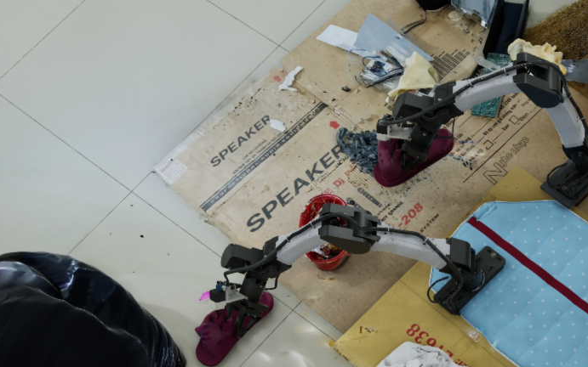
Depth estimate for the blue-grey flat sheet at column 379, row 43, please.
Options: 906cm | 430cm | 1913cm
430cm
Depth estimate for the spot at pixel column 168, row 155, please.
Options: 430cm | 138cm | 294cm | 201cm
430cm
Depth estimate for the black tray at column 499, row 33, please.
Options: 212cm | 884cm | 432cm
432cm
